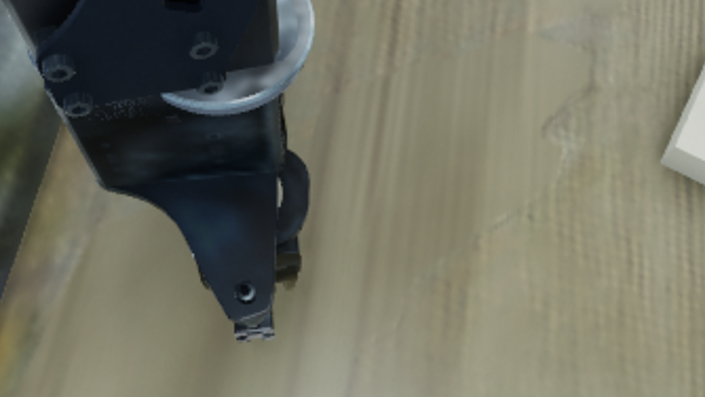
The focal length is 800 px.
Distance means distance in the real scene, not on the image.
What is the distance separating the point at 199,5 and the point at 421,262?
0.573 feet

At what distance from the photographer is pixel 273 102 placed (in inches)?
6.87

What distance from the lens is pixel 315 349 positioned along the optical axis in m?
0.275

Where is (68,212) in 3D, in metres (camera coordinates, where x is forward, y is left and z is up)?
(0.291, 0.103, -0.005)

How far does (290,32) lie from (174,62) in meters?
0.034

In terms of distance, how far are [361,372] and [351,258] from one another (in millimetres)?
41

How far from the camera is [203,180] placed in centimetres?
20.2

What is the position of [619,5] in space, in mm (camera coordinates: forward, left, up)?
(340, -115, 83)

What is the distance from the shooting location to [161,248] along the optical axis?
0.942 ft

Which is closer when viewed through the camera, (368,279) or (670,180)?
(368,279)

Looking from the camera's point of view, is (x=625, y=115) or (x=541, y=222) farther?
(x=625, y=115)

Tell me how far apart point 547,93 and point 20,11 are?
232mm

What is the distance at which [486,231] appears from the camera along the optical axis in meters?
0.295

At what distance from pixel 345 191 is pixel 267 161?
4.08 inches

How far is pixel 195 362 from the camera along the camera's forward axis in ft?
0.890

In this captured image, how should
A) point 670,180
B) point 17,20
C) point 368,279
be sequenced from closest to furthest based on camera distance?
point 17,20
point 368,279
point 670,180

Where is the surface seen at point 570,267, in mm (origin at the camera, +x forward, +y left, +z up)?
(291, -79, -25)

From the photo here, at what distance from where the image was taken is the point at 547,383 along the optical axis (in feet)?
0.897

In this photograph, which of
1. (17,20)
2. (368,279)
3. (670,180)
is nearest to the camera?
(17,20)

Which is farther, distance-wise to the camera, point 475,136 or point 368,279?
point 475,136

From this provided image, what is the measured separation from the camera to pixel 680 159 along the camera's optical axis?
301 mm

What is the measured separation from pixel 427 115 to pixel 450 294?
73 millimetres

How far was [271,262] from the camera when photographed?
194 millimetres
